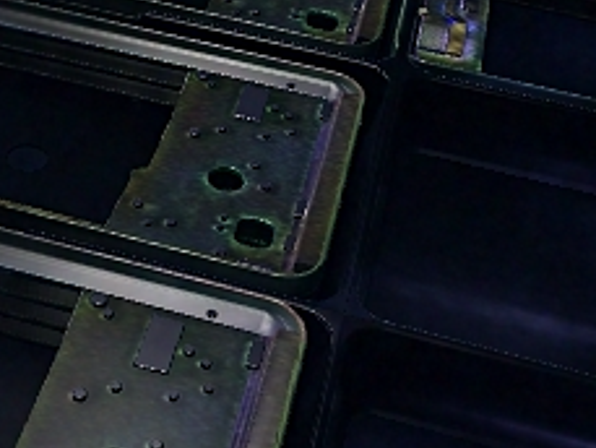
which of point (589, 201) and point (284, 227) does the camera see from farther away
point (589, 201)

Distance of point (126, 154) from camera < 22 centimeters?
nope

If I drew a straight line from point (81, 113) to point (589, 201), how long would it be?
13.7 centimeters

Please compare point (81, 113) and point (253, 423) and say which is nearer to the camera.
point (253, 423)

